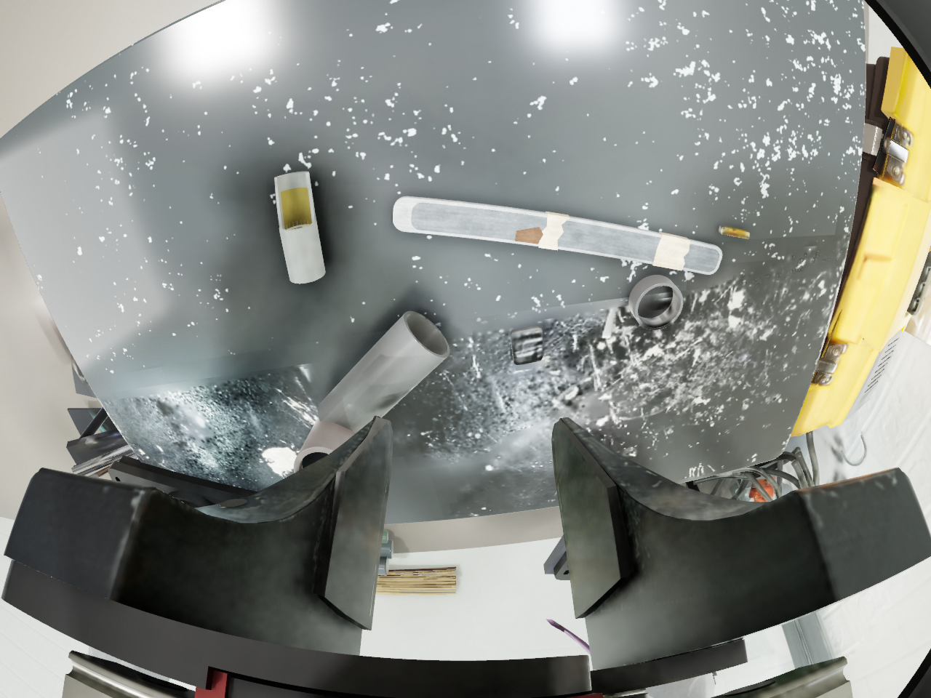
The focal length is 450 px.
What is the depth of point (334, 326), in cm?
27.4
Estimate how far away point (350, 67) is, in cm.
19.1
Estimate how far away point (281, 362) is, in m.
0.288
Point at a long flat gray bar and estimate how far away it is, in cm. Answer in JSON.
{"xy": [596, 235], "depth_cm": 23.9}
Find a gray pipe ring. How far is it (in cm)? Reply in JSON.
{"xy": [644, 282], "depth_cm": 25.6}
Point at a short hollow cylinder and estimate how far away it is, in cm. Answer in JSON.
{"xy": [294, 237], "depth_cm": 21.9}
